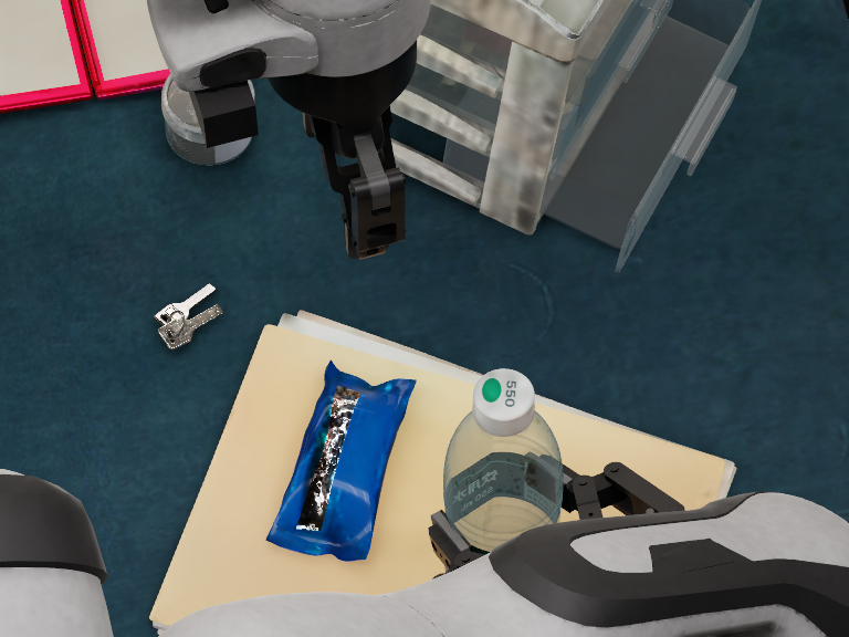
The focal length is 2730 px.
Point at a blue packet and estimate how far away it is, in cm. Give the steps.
Location: (317, 512)
Opposite edges: (299, 450), (385, 474)
Apparent size = √((385 − 299)² + (474 − 450)²) = 89 px
Real size ≈ 5.3 cm
Distance from the camera = focal length × real size ÷ apparent size = 2730 × 5.3 ÷ 89 = 162.6 cm
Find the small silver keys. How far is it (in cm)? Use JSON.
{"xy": [181, 312], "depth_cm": 168.5}
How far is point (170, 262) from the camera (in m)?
1.721
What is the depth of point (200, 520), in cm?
162.2
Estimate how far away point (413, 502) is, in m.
1.636
